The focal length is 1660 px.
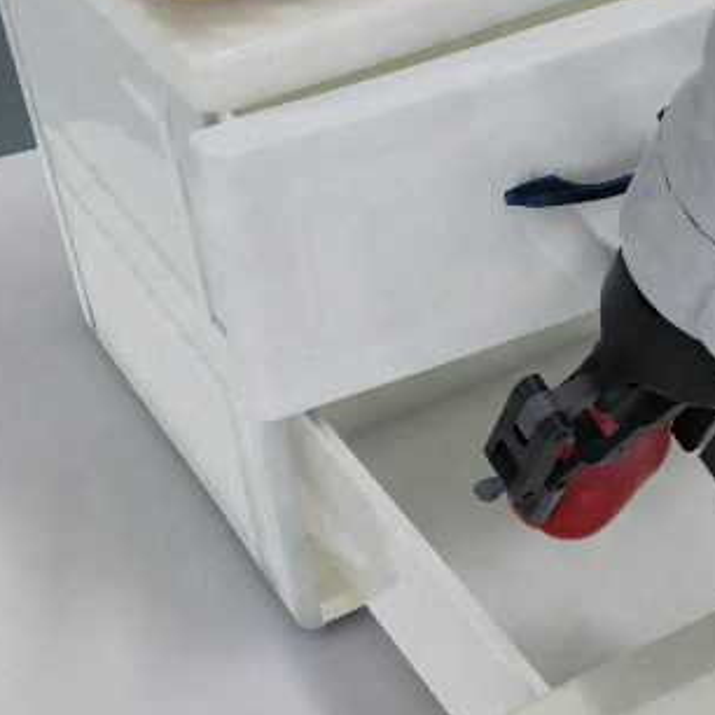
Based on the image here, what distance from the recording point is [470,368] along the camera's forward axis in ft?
3.231

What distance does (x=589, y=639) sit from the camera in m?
0.819

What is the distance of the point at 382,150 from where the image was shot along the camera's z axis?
27.03 inches

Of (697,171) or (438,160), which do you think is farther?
(438,160)

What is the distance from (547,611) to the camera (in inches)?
32.96

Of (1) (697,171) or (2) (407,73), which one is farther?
(2) (407,73)

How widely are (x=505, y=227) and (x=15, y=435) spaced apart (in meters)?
0.417

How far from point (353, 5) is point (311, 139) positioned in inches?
2.49

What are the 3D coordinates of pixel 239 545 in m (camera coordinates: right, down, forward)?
(-0.066, 0.105, 0.930)

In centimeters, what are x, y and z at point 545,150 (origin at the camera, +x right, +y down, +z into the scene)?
(8.2, -9.0, 72.0)

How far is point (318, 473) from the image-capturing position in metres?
0.814

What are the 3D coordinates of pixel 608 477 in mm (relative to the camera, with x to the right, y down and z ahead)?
(102, 49, 672)

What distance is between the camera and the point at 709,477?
90.1 centimetres

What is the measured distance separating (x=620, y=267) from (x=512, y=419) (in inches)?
2.86

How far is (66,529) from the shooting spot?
0.957m

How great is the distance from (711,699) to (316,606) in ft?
0.927

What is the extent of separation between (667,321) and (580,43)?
0.187 metres

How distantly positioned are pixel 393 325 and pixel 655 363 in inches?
7.55

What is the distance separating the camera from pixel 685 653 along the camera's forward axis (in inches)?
24.62

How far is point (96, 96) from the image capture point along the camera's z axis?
847 millimetres
